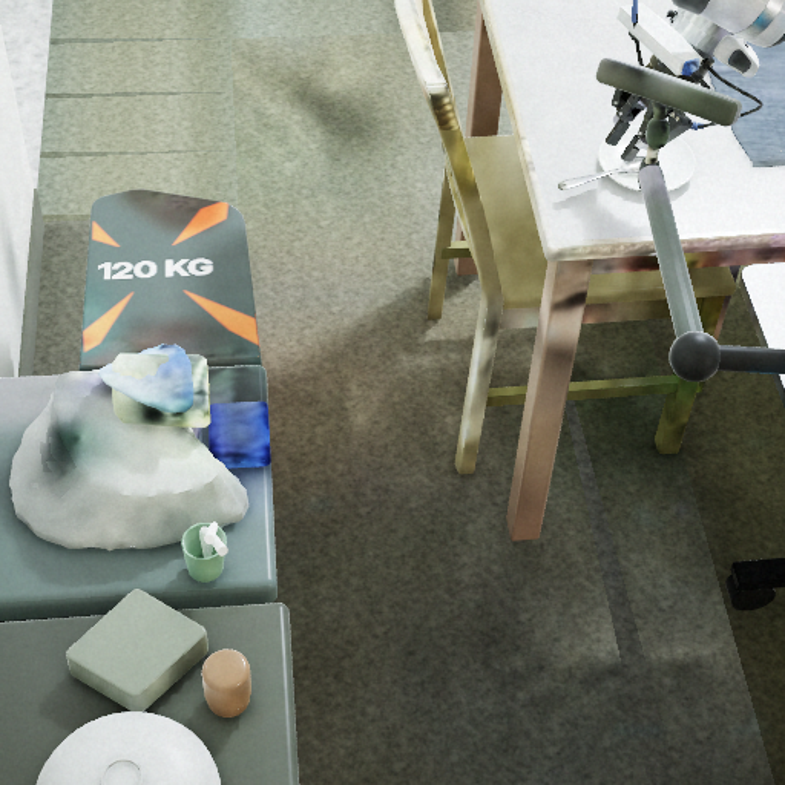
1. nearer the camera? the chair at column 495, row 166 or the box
The box.
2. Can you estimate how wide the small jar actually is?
Approx. 6 centimeters.
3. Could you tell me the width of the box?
Approx. 14 centimeters.
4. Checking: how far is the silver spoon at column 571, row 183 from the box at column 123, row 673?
Approx. 89 centimeters.
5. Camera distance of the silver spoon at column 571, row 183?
Approx. 205 centimeters.
